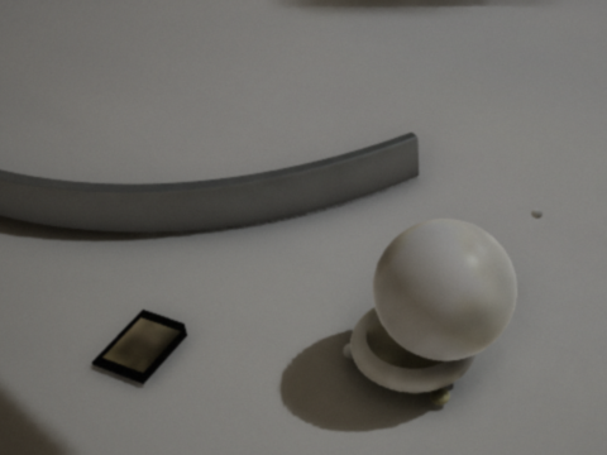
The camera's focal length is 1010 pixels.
the memory card at x=138, y=360 depth estimate - 15.0 inches
relative depth the surface at x=543, y=225 wrt the surface at x=405, y=403 - 2.8 inches
range the memory card at x=138, y=360 to the surface at x=275, y=410 - 2.3 inches
the surface at x=543, y=225 ↔ the surface at x=364, y=92 distance - 5.5 inches
the surface at x=288, y=302 depth value - 15.8 inches
the surface at x=488, y=65 distance from viewpoint - 21.2 inches
distance from camera to the surface at x=512, y=99 - 20.0 inches
the surface at x=512, y=99 ↔ the surface at x=405, y=403 distance - 8.3 inches
